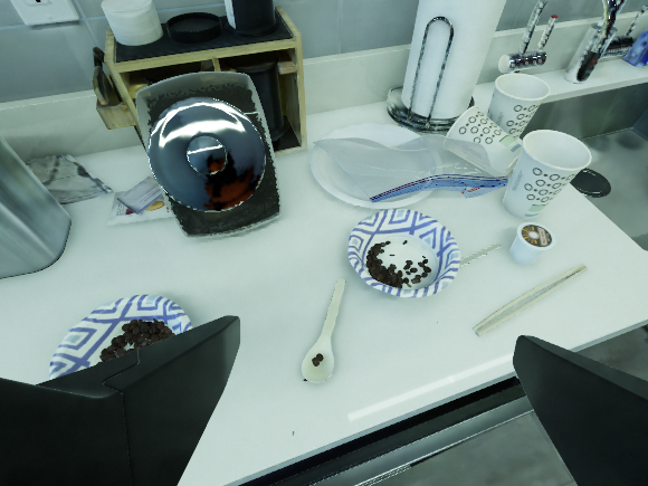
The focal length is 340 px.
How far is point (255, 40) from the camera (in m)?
0.489
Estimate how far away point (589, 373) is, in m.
0.078
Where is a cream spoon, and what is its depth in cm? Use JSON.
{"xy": [318, 372], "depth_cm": 40.0}
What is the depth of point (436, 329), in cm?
43.8
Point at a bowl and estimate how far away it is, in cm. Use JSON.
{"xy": [402, 225], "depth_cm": 51.6}
